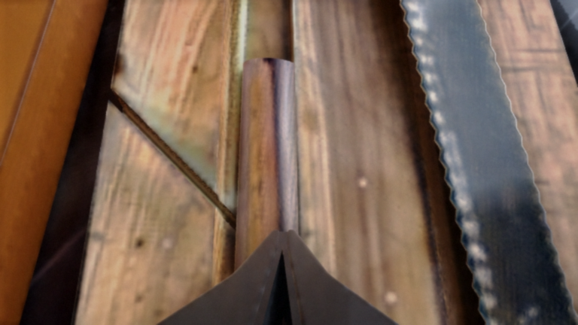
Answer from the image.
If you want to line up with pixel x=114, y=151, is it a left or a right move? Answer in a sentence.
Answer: To center on pixel x=114, y=151, the arm must translate left.
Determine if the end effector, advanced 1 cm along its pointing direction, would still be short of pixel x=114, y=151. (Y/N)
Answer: Y
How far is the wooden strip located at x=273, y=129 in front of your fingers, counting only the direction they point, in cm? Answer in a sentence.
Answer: Projected onto the approach axis, the distance from the fingertips to the wooden strip located at x=273, y=129 comes to 3.3 cm.
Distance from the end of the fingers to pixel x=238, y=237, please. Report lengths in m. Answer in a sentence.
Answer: Pixel x=238, y=237 lies roughly 0.014 m from the fingertips.
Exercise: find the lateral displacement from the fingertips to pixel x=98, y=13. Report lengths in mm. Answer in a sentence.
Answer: In the left-right direction, pixel x=98, y=13 is displaced from the claw by 81 mm left.
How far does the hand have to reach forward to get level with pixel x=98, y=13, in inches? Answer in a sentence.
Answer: Along where the gripper points, the separation between its tips and pixel x=98, y=13 is 4.6 in.
